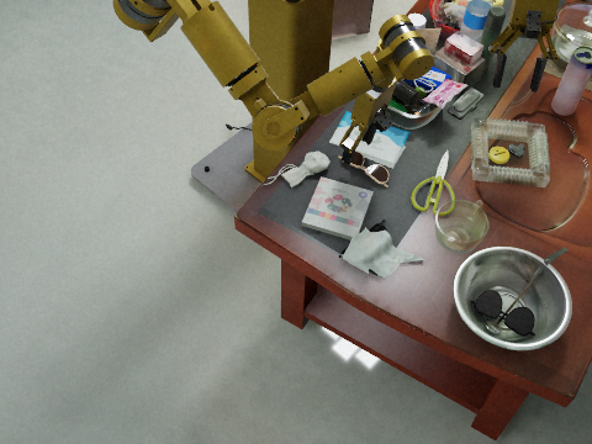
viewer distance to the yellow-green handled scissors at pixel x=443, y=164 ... 1.72 metres
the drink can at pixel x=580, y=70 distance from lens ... 1.70 metres
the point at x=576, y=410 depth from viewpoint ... 1.96 metres
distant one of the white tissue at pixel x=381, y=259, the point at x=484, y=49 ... The point at x=484, y=49
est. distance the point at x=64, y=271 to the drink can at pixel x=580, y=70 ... 1.47 metres
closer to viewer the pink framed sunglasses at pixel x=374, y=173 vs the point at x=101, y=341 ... The pink framed sunglasses at pixel x=374, y=173
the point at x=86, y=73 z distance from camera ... 2.64 metres
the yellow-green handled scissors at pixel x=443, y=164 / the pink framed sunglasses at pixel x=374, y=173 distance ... 0.16 metres
